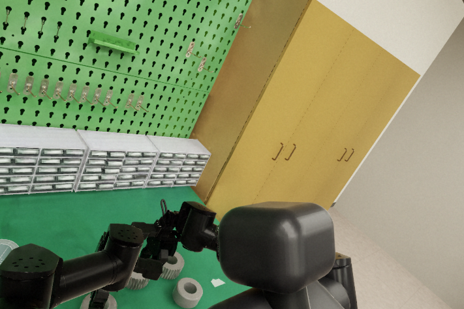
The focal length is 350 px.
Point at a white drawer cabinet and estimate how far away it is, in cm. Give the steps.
Pixel: (25, 159)
Opposite edges: (25, 193), (30, 125)
Size in pixels = √((30 − 25)² + (193 − 125)²) = 68 px
Real size ≈ 26.1 cm
Distance = focal length × real size ÷ size in pixels = 350 × 26.1 ÷ 68 = 134.3 cm
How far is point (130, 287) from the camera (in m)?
1.18
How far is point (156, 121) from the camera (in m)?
1.71
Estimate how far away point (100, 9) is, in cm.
124.5
